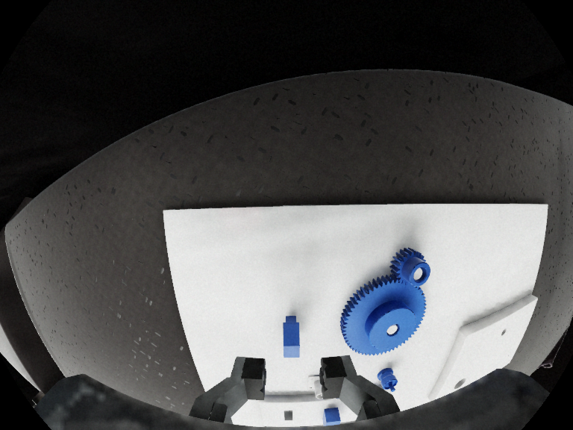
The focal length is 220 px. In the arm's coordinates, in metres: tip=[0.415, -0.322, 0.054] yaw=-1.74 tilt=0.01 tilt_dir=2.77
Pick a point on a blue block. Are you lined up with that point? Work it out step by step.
Blue block: pixel (293, 330)
Going straight down, the gripper lands at: (292, 352)
Gap right in the image ≈ 0.000 m
Gap up in the image ≈ 0.009 m
Image right, in the arm's axes = (cos(yaw), sin(yaw)) = (cos(-1.74), sin(-1.74)) = (-0.168, -0.986)
Image up, in the arm's axes = (-sin(yaw), cos(yaw)) = (0.986, -0.168)
Move = gap right · image right + gap up · image up = 0.000 · (-0.168, -0.986) + 0.009 · (0.986, -0.168) = (0.009, -0.002) m
New position = tip + move = (0.415, -0.322) + (0.009, -0.002) = (0.424, -0.324) m
Length of the move = √(0.009² + (-0.002)²) = 0.009 m
Lined up (within 0.02 m)? 0.009 < 0.02, so yes
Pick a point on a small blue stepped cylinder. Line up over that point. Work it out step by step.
Small blue stepped cylinder: pixel (384, 375)
Going straight down, the gripper lands at: (292, 352)
Gap right in the image ≈ 0.078 m
Gap up in the image ≈ -0.057 m
Image right, in the arm's axes = (cos(yaw), sin(yaw)) = (cos(-1.74), sin(-1.74)) = (-0.168, -0.986)
Image up, in the arm's axes = (-sin(yaw), cos(yaw)) = (0.986, -0.168)
Move = gap right · image right + gap up · image up = 0.078 · (-0.168, -0.986) + (-0.057) · (0.986, -0.168) = (-0.069, -0.067) m
New position = tip + move = (0.415, -0.322) + (-0.069, -0.067) = (0.346, -0.389) m
Length of the move = √((-0.069)² + (-0.067)²) = 0.096 m
Lined up before moving (within 0.02 m)? 0.096 ≥ 0.02, so no
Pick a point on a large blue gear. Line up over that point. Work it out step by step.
Large blue gear: pixel (392, 304)
Going straight down, the gripper lands at: (292, 352)
Gap right in the image ≈ 0.061 m
Gap up in the image ≈ 0.022 m
Image right, in the arm's axes = (cos(yaw), sin(yaw)) = (cos(-1.74), sin(-1.74)) = (-0.168, -0.986)
Image up, in the arm's axes = (-sin(yaw), cos(yaw)) = (0.986, -0.168)
Move = gap right · image right + gap up · image up = 0.061 · (-0.168, -0.986) + 0.022 · (0.986, -0.168) = (0.011, -0.064) m
New position = tip + move = (0.415, -0.322) + (0.011, -0.064) = (0.426, -0.386) m
Length of the move = √(0.011² + (-0.064)²) = 0.065 m
Lined up before moving (within 0.02 m)? 0.065 ≥ 0.02, so no
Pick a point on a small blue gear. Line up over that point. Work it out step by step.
Small blue gear: pixel (410, 263)
Going straight down, the gripper lands at: (292, 352)
Gap right in the image ≈ 0.069 m
Gap up in the image ≈ 0.049 m
Image right, in the arm's axes = (cos(yaw), sin(yaw)) = (cos(-1.74), sin(-1.74)) = (-0.168, -0.986)
Image up, in the arm's axes = (-sin(yaw), cos(yaw)) = (0.986, -0.168)
Move = gap right · image right + gap up · image up = 0.069 · (-0.168, -0.986) + 0.049 · (0.986, -0.168) = (0.037, -0.076) m
New position = tip + move = (0.415, -0.322) + (0.037, -0.076) = (0.452, -0.398) m
Length of the move = √(0.037² + (-0.076)²) = 0.085 m
Lined up before moving (within 0.02 m)? 0.085 ≥ 0.02, so no
